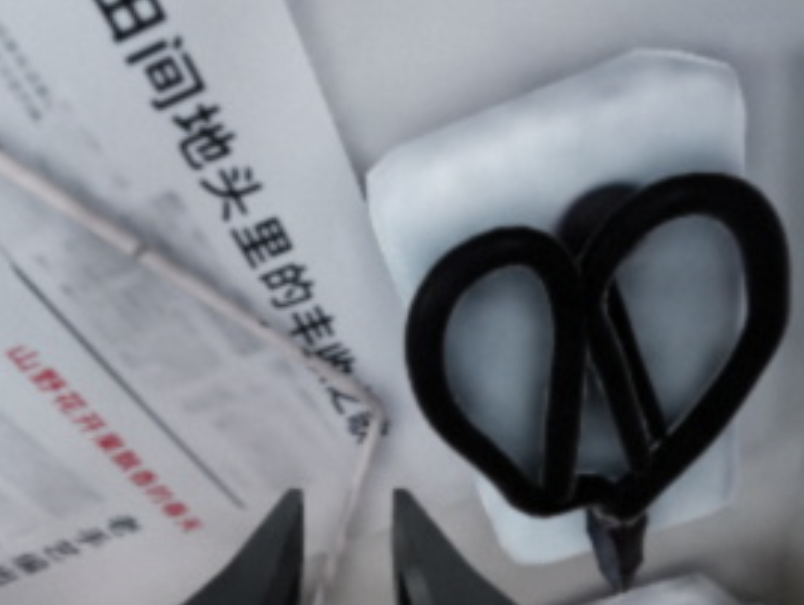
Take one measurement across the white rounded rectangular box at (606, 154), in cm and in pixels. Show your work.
Physical size ≈ 7.5 cm
Endpoints: (381, 246), (741, 100)
Size in pixels = √((741 − 381)² + (246 − 100)²) = 388 px
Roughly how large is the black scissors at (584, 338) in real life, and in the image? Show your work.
Physical size ≈ 8.7 cm
Endpoints: (491, 487), (690, 170)
Size in pixels = √((690 − 491)² + (487 − 170)²) = 374 px
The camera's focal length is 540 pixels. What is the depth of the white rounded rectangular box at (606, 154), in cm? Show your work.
Distance from the camera = focal length × physical size / size in pixels = 540 × 7.5 / 388 = 10.4 cm
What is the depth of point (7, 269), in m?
0.13
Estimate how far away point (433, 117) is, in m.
0.12
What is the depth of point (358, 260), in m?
0.14
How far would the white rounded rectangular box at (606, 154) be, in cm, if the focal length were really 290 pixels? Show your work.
Distance from the camera = focal length × physical size / size in pixels = 290 × 7.5 / 388 = 5.6 cm
